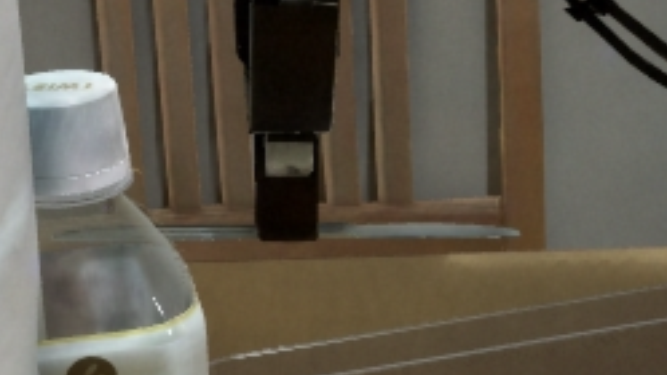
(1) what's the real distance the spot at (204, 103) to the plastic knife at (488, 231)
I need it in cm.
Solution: I'd say 93 cm.
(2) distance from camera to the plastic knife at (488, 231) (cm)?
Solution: 61 cm, roughly.
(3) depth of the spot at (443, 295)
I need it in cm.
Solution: Roughly 81 cm from the viewpoint.
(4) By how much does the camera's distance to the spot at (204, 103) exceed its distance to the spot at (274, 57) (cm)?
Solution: About 98 cm.
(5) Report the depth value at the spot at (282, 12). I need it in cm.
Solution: Somewhere near 53 cm.
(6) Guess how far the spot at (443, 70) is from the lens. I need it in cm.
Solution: The spot at (443, 70) sits about 150 cm away.
